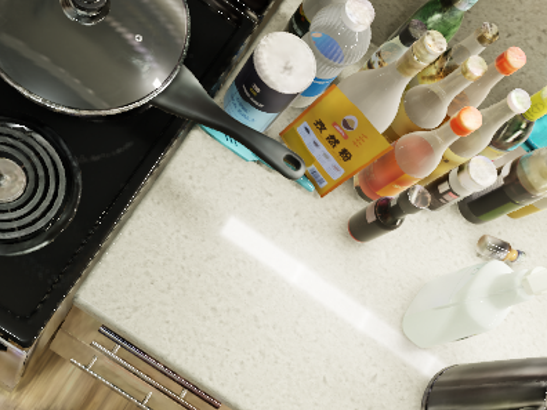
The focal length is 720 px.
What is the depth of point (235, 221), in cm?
100.1
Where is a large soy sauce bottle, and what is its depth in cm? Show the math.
Position in the image: (526, 176)
Opposite edges: (521, 155), (542, 198)
Size in pixels = √((542 - 521)² + (198 - 155)²) = 48 px
Actual size ≈ 6.6 cm
Distance = focal length · actual size / size in pixels = 720 · 6.6 / 48 = 99.0 cm
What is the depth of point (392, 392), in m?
1.011
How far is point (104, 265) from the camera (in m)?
0.930
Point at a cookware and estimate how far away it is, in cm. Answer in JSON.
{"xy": [84, 4], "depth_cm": 82.0}
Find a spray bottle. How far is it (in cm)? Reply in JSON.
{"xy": [466, 305], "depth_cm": 90.3}
